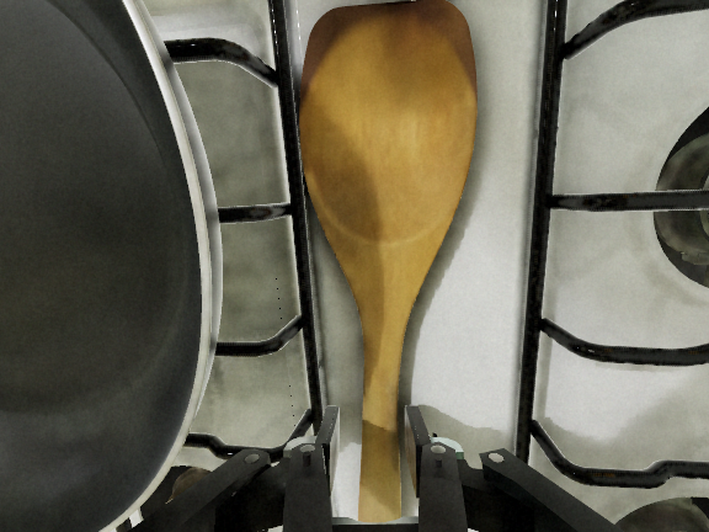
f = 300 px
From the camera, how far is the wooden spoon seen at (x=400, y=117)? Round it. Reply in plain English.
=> The scene depth at the wooden spoon seen at (x=400, y=117) is 12 centimeters.
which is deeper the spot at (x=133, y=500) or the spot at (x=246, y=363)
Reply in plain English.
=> Ranking the spot at (x=133, y=500) and the spot at (x=246, y=363) by depth, the farther comes out as the spot at (x=246, y=363).
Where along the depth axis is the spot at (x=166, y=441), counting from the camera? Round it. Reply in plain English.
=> The distance between the lens and the spot at (x=166, y=441) is 11 centimeters.
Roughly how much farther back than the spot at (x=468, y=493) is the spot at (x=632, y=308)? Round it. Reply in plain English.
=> The front-to-back separation from the spot at (x=468, y=493) back to the spot at (x=632, y=308) is 5 centimeters.
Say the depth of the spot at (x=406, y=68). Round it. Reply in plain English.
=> The camera is separated from the spot at (x=406, y=68) by 12 centimeters.
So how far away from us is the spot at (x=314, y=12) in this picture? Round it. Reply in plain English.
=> The spot at (x=314, y=12) sits 12 centimeters from the camera.
